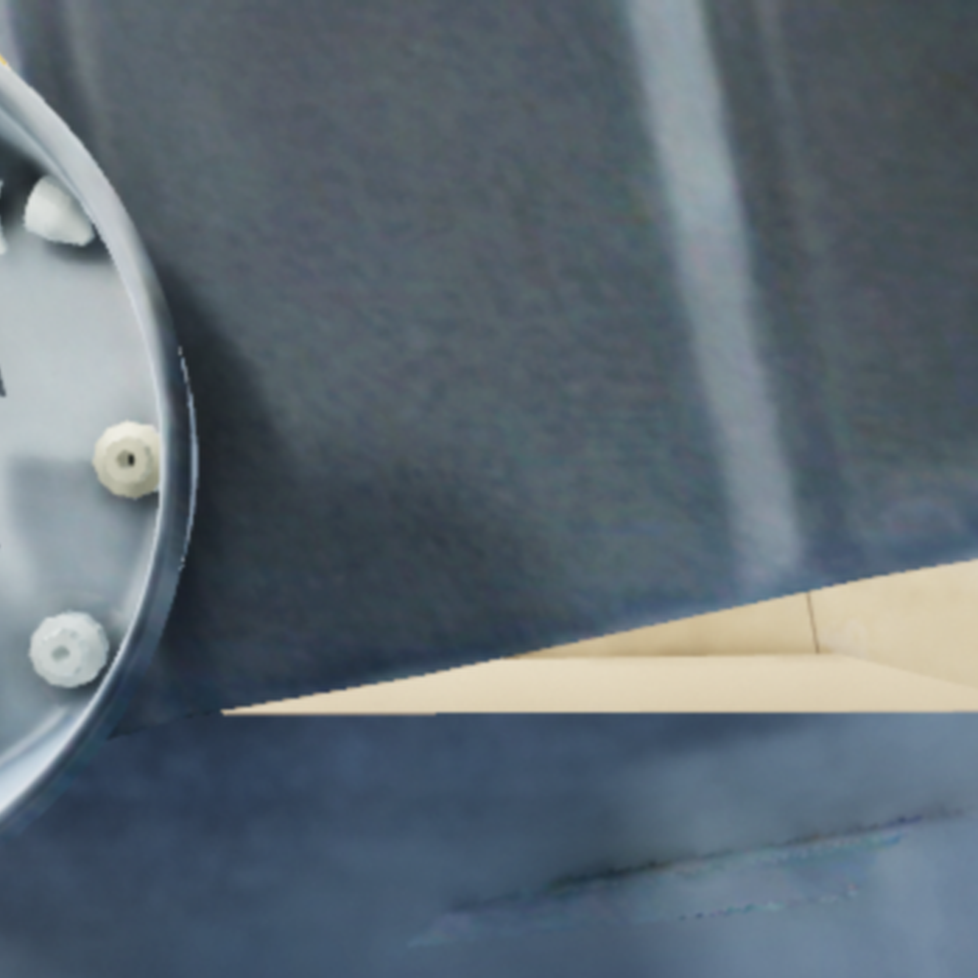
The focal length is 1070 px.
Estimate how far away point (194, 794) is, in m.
0.32
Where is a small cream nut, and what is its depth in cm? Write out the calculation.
Position in the image: (110, 459)
Endpoints: (127, 422), (127, 496)
Span in pixels = 496 - 422 = 74 px
Real span ≈ 1.4 cm
Distance from the camera = focal length * real span / span in pixels = 1070 * 1.4 / 74 = 20.2 cm
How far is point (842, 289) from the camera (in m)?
0.21
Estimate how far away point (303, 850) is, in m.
0.31
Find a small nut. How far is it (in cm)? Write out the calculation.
Position in the image: (74, 635)
Endpoints: (31, 649), (108, 649)
Span in pixels = 108 - 31 = 77 px
Real span ≈ 1.5 cm
Distance from the camera = focal length * real span / span in pixels = 1070 * 1.5 / 77 = 20.8 cm
